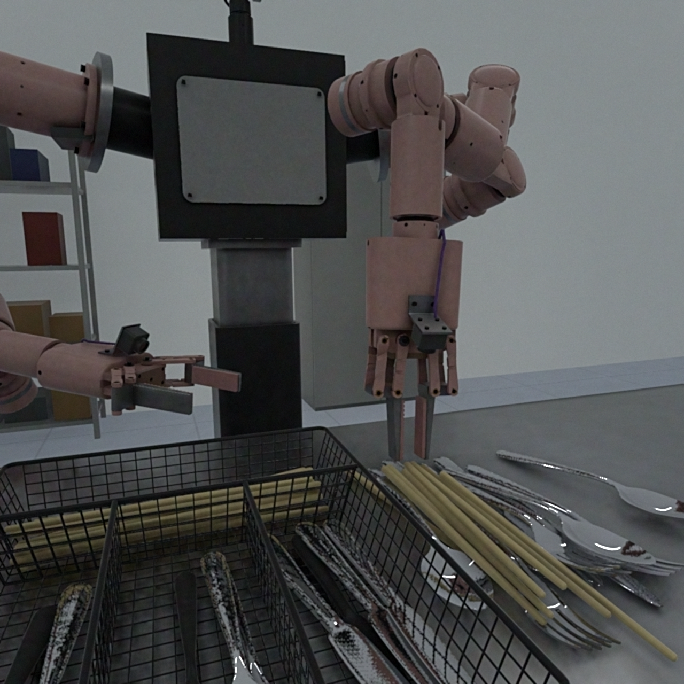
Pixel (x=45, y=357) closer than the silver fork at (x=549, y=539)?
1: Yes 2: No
2
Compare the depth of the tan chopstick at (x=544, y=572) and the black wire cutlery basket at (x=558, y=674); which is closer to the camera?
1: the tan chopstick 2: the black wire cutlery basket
2
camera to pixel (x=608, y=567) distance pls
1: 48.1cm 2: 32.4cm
2
